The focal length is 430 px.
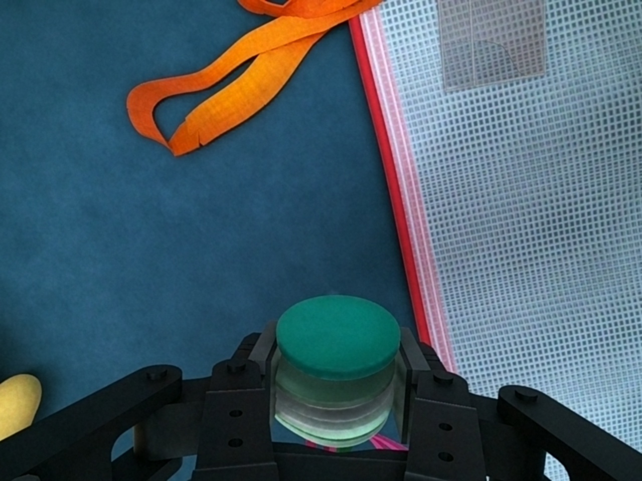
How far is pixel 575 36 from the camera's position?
195mm

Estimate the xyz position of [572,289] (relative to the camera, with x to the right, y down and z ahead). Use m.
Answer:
(0.128, 0.025, 0.218)

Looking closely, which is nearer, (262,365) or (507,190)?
(262,365)

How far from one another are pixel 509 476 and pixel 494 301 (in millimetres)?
133

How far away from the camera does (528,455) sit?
98 mm

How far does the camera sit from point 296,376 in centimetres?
12.8

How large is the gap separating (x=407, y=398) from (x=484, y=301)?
12.2cm

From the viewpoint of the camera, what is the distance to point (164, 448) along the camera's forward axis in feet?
0.335

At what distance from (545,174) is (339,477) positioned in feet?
0.609

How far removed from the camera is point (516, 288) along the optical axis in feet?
0.723

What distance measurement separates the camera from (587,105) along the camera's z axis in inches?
7.85

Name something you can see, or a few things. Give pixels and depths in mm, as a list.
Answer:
- colourful feather shuttlecock (332, 336): 125 mm
- orange neck ribbon (255, 91): 209 mm

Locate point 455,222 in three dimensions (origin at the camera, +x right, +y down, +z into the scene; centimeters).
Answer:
(6.7, -0.9, 21.6)

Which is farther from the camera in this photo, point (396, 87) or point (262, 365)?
point (396, 87)

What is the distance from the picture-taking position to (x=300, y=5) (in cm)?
19.6

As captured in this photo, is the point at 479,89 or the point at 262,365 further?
the point at 479,89

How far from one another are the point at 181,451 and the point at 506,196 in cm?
18.0

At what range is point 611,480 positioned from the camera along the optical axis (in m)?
0.075
